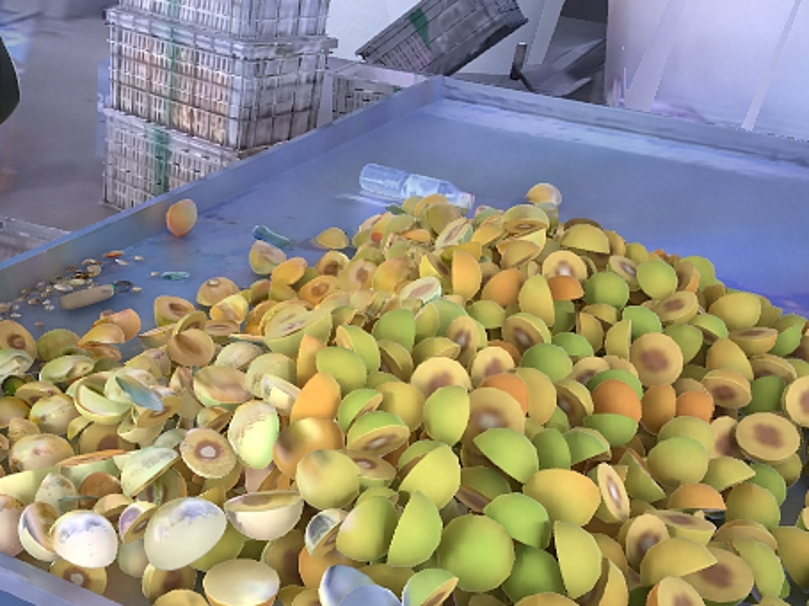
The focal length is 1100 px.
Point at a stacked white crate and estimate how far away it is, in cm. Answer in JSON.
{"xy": [169, 82], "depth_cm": 278.4}
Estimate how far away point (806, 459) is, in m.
1.28
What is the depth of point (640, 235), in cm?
199.0
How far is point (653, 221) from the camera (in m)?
2.08
